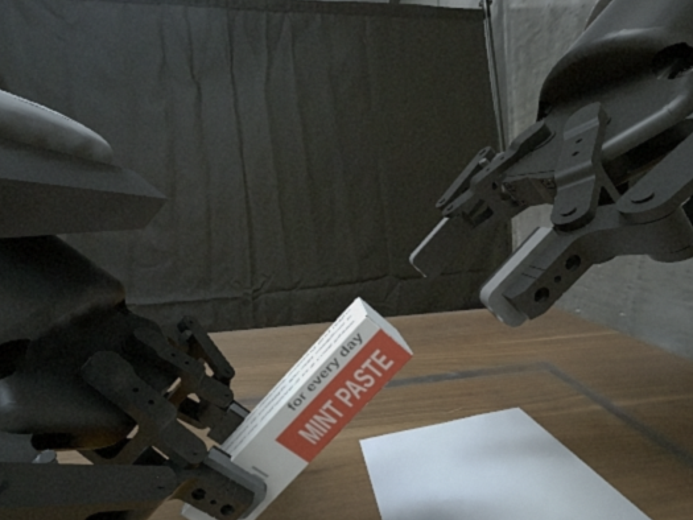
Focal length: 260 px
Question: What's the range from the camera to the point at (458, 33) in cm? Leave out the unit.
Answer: 75.8

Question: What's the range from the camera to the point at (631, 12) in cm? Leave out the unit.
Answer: 11.3

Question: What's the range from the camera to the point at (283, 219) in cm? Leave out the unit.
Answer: 72.1

